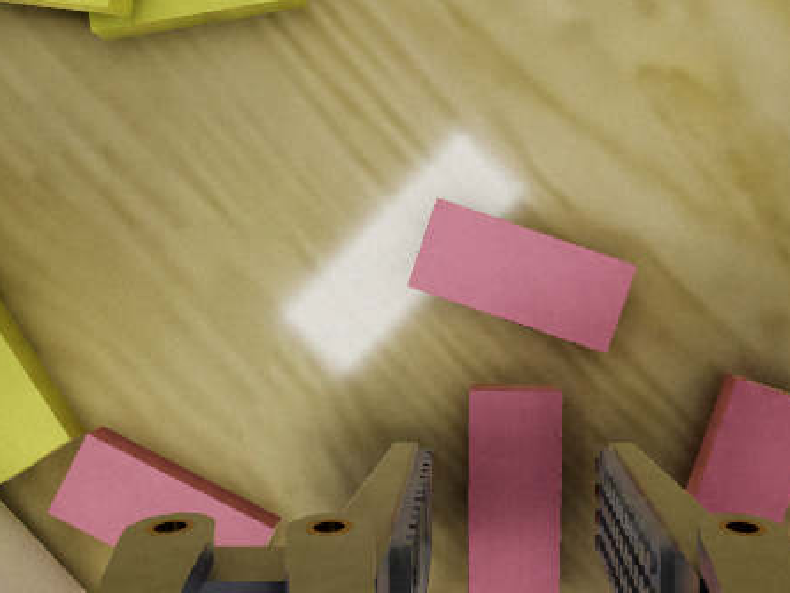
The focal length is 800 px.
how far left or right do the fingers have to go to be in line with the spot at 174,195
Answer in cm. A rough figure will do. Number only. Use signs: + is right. -7
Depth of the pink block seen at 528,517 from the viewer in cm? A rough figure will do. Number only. 17
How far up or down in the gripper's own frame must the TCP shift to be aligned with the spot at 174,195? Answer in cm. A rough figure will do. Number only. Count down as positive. -6
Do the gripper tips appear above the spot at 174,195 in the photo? no
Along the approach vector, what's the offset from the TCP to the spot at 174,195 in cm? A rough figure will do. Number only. 2
